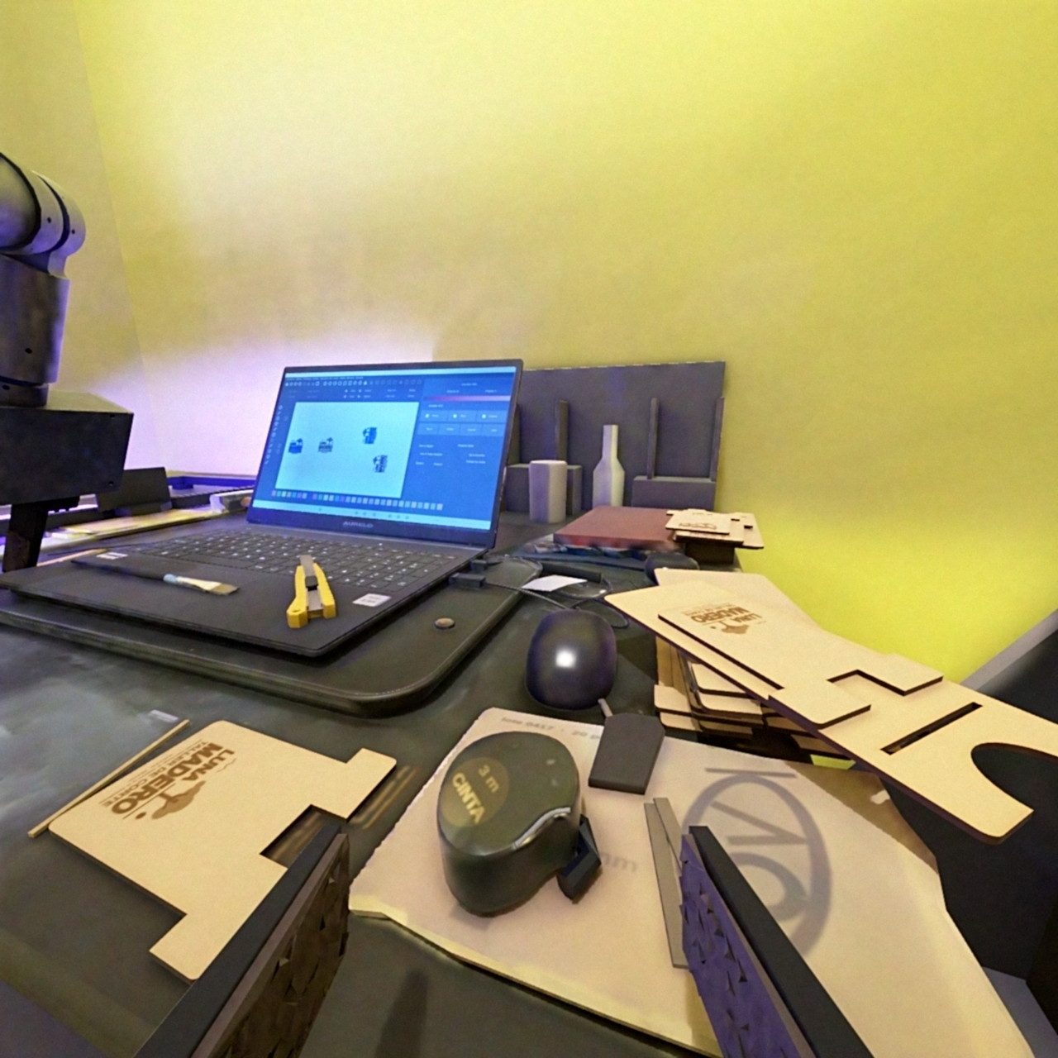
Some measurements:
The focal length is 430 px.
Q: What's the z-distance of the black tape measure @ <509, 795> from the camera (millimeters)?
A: approximately 147 mm
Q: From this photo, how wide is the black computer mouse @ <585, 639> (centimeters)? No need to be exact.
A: approximately 6 cm
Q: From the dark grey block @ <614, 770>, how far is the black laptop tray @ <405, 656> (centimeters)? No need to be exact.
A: approximately 14 cm
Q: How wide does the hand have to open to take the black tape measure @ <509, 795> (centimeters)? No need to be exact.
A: approximately 5 cm
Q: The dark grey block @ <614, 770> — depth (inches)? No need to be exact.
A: approximately 7 in
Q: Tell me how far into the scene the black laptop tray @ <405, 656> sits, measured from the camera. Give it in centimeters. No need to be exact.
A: approximately 27 cm
